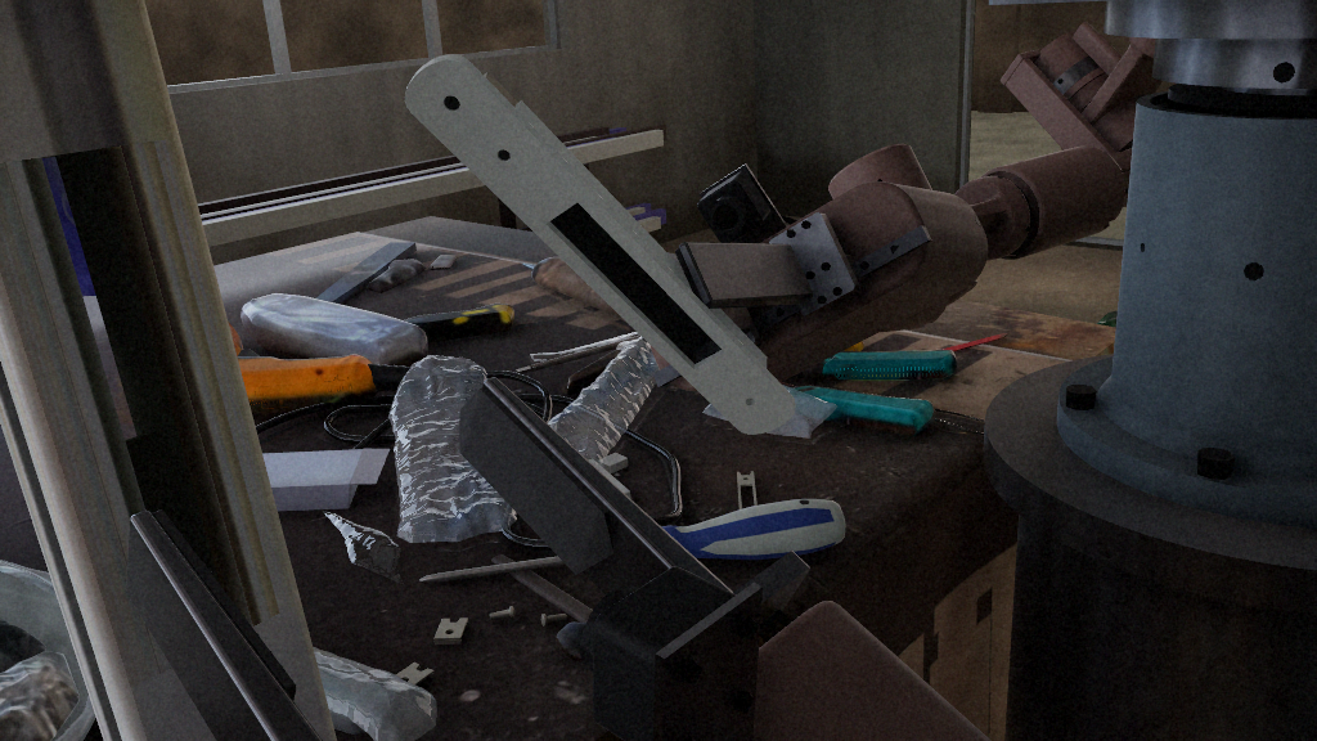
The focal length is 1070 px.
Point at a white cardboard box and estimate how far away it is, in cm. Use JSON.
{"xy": [302, 492], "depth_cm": 74.7}
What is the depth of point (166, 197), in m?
0.31
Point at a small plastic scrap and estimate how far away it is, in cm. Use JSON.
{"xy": [374, 544], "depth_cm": 68.4}
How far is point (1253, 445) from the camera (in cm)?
32.4
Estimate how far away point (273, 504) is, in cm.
34.6
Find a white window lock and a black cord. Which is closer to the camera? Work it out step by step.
White window lock: at (651, 290), depth ≈ 40.6 cm
Black cord: at (356, 407), depth ≈ 91.2 cm
Depths: 40.6 < 91.2
Closer to the camera: white window lock
